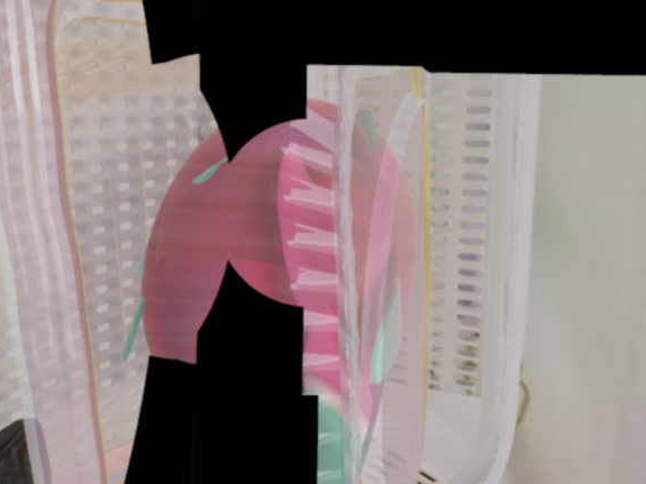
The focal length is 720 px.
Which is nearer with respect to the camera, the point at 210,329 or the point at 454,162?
the point at 210,329

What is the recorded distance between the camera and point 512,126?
0.964 feet

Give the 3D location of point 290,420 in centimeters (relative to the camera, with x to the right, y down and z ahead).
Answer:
(-0.1, 0.4, 1.8)

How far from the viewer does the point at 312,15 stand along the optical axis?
0.68 inches

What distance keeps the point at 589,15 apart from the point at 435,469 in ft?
1.016

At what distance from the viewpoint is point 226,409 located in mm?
18

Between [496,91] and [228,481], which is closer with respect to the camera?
[228,481]

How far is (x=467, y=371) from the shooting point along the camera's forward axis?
32.0 cm

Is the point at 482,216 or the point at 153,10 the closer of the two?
the point at 153,10

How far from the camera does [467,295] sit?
1.031 ft

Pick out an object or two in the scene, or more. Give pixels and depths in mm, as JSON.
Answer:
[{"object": "white plastic basket", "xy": [476, 464], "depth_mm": 314}]

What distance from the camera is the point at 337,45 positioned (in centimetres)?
1.8

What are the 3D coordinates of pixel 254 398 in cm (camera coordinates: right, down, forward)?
(-0.2, 0.4, 1.8)

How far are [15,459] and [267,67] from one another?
0.097 metres

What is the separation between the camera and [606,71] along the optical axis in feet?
0.057

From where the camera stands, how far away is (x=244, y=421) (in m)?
0.018

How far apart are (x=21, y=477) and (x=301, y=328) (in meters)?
0.097
